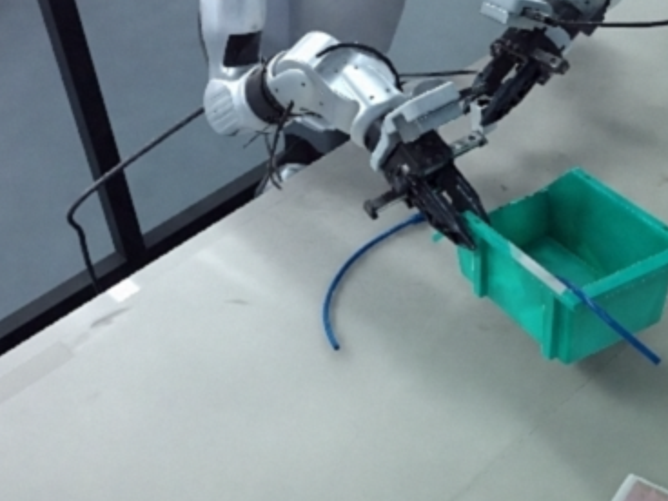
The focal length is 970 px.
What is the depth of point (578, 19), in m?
0.95
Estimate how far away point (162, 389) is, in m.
0.84
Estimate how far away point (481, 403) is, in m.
0.78
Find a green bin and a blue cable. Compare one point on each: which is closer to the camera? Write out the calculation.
Green bin: at (585, 227), depth ≈ 82.8 cm
Blue cable: at (338, 276), depth ≈ 91.6 cm
Depths: 82.8 < 91.6
Answer: green bin
